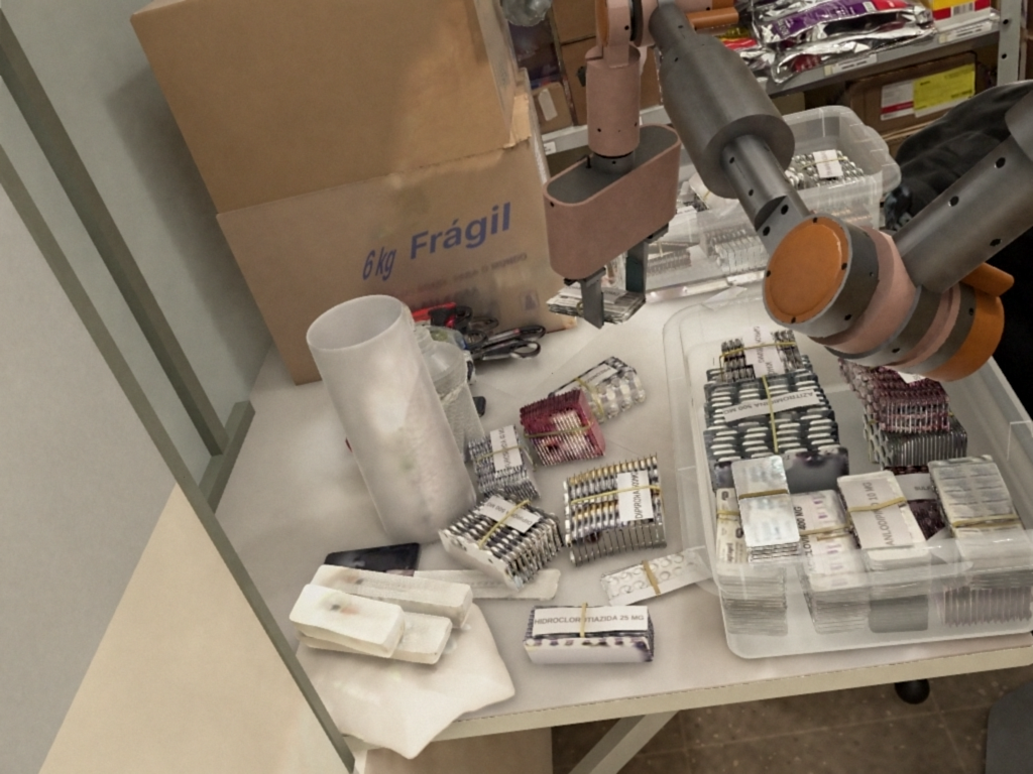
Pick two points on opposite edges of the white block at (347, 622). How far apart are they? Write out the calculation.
Actual size ≈ 3.9 cm
Edge pixels: (342, 643), (354, 595)
Size in pixels = √((354 − 342)² + (643 − 595)²) = 49 px
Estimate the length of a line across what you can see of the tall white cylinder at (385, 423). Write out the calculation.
Actual size ≈ 9.1 cm
Edge pixels: (347, 439), (439, 402)
Size in pixels = √((439 − 347)² + (439 − 402)²) = 99 px
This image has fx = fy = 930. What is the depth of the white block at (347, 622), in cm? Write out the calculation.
Distance = focal length × actual size / size in pixels = 930 × 3.9 / 49 = 74.0 cm
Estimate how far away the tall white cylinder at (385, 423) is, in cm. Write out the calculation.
Distance = focal length × actual size / size in pixels = 930 × 9.1 / 99 = 85.5 cm
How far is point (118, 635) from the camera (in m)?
0.464
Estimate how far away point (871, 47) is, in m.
1.357
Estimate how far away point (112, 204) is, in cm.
99.2
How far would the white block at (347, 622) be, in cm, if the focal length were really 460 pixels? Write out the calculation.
Distance = focal length × actual size / size in pixels = 460 × 3.9 / 49 = 36.6 cm
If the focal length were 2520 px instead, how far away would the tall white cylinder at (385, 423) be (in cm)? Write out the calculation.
Distance = focal length × actual size / size in pixels = 2520 × 9.1 / 99 = 231.6 cm
